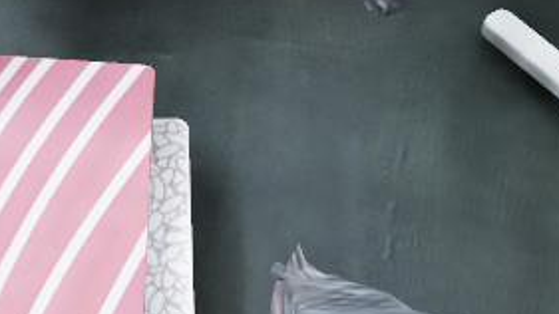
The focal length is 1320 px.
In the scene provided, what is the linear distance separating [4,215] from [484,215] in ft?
0.277

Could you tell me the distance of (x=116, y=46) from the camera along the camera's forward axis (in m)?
0.235

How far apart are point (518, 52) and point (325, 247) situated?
2.02 inches

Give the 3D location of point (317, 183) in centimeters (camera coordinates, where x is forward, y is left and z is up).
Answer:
(22.3, -0.6, -0.5)

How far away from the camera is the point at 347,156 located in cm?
22.7

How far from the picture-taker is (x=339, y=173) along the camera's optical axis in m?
0.225

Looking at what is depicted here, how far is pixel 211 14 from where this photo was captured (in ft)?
0.790

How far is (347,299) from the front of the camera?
14.1 cm

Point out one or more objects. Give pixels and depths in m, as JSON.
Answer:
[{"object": "toy salmon slice", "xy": [86, 181], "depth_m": 0.181}]

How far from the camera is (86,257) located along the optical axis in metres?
0.175

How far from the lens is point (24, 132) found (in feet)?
0.603

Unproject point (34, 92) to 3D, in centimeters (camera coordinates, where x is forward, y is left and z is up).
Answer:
(18.8, 3.5, 0.9)

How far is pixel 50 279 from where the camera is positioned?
17.2 centimetres
